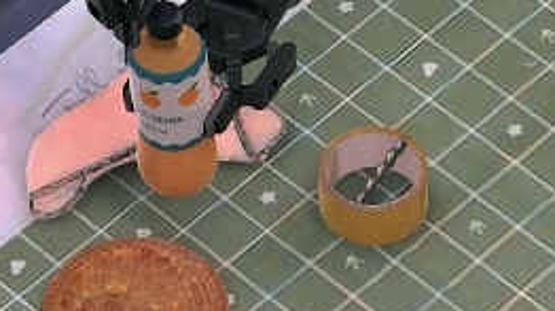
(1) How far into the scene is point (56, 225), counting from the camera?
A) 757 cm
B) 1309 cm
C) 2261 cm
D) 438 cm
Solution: D
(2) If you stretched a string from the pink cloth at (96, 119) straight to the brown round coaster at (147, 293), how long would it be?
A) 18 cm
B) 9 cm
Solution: A
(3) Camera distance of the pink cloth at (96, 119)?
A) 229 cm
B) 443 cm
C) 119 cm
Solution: B
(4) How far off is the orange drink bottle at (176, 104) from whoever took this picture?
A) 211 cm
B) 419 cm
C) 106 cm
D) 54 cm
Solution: B
